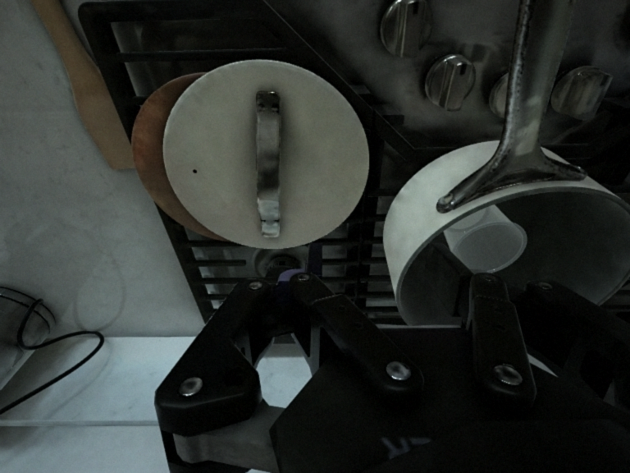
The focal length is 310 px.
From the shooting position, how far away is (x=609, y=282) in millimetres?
283

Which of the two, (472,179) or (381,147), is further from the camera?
(381,147)

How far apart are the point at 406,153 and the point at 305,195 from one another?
0.365 feet

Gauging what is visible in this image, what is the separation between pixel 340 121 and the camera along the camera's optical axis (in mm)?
282

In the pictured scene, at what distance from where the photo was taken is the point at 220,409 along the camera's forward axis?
2.78 inches

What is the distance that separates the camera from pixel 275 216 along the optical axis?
0.320 metres

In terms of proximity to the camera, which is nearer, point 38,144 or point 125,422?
point 38,144

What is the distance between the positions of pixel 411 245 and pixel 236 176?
7.07 inches

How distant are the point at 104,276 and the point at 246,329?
0.519 m

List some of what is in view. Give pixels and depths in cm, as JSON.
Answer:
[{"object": "white pot lid", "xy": [263, 138], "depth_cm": 27.1}, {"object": "hob knob", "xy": [580, 86], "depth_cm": 28.8}]

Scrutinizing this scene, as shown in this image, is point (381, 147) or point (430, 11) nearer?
point (430, 11)

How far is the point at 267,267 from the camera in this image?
48.0cm

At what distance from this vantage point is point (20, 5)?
0.921 feet

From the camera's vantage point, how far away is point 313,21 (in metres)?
0.282

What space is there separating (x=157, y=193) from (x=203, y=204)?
0.052 metres

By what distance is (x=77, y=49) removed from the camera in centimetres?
29.6

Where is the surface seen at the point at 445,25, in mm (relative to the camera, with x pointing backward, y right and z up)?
(-282, 119, 192)

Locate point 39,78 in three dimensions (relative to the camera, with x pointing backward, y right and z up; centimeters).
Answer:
(-31.9, -28.3, 16.3)
